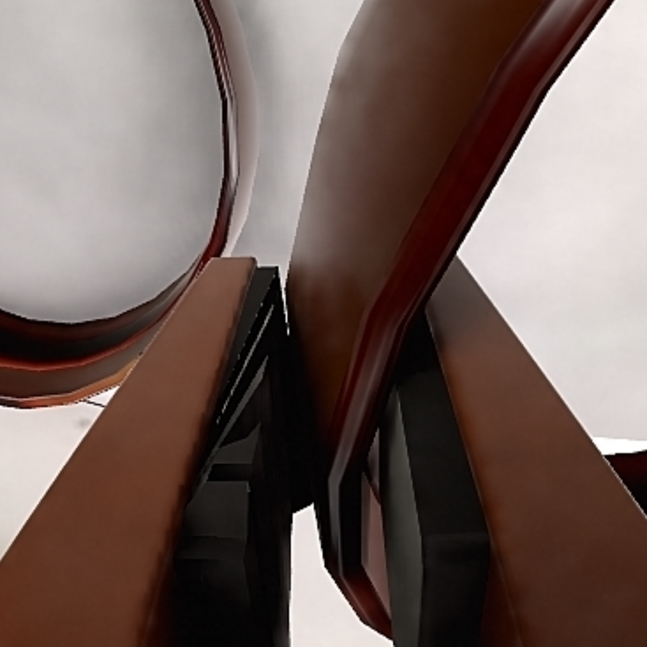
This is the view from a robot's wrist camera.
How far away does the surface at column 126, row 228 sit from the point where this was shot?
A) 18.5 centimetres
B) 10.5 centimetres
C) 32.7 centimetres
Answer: A
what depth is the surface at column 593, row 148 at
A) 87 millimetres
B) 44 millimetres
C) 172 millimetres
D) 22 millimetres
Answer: C
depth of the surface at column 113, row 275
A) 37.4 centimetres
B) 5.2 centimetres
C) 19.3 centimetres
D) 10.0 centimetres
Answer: C
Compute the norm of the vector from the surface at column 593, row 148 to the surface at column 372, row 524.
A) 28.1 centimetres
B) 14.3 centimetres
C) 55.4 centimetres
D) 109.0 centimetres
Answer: B
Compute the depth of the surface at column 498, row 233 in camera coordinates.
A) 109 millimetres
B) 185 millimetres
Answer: B
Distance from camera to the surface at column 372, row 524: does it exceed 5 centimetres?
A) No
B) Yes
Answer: B
